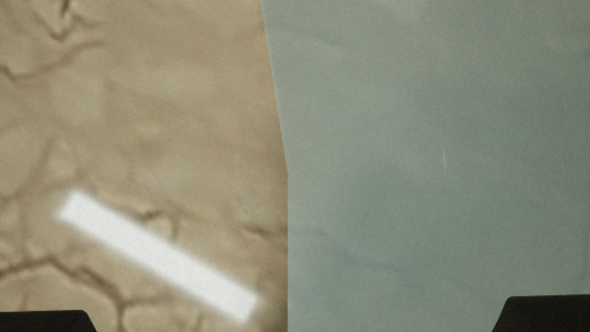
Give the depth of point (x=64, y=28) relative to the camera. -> ~169 mm
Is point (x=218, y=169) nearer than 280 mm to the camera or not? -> Yes
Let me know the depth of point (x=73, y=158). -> ~168 mm
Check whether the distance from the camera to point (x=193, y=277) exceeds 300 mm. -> No
